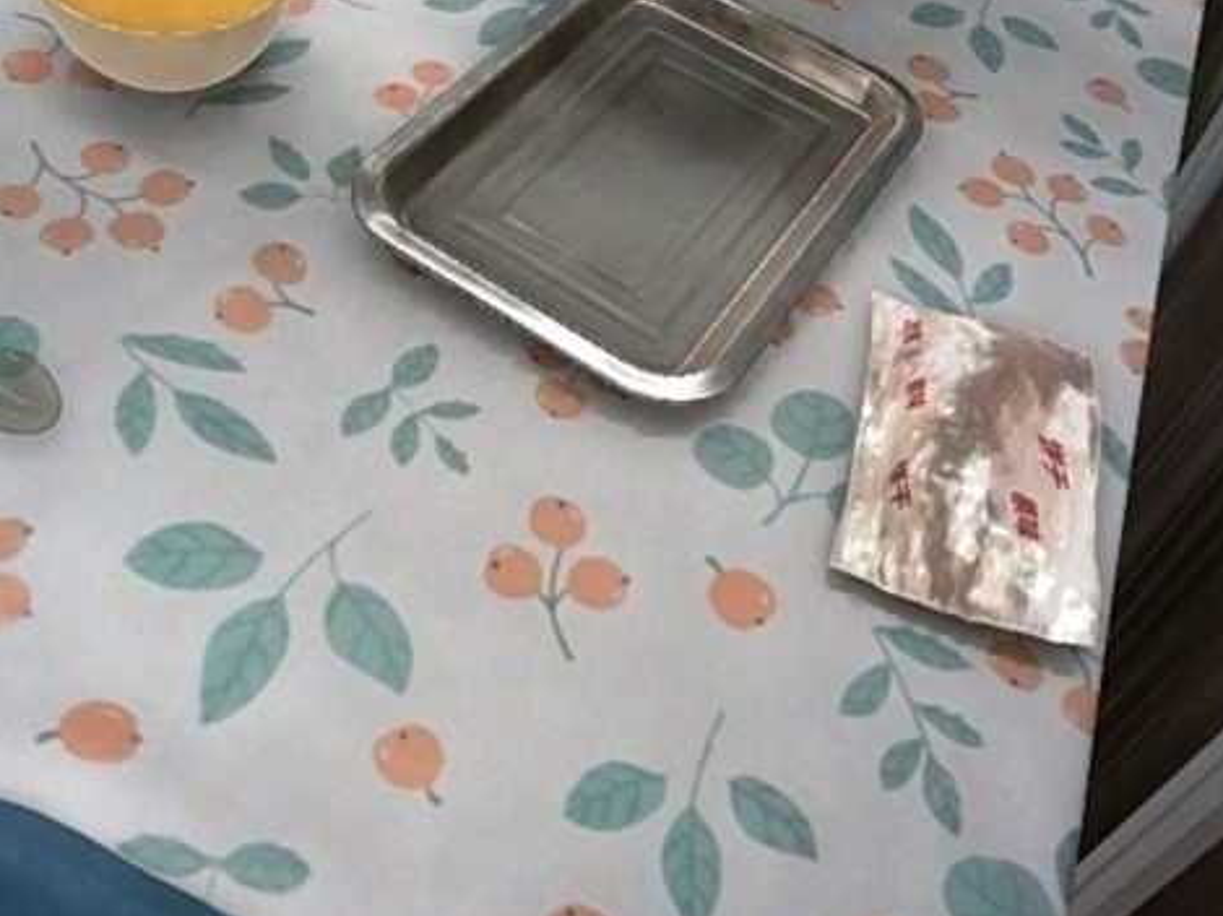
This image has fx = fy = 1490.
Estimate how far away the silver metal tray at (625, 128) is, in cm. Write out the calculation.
True span: about 18.7 cm
Opposite edges: (477, 62), (821, 273)
Apparent span = sqrt((821 - 477)^2 + (273 - 62)^2) = 404 px
Distance from the camera = focal length * true span / apparent span = 1490 * 18.7 / 404 = 69.0 cm
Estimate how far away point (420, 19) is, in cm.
74.0
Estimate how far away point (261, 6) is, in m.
0.654
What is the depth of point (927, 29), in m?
0.802
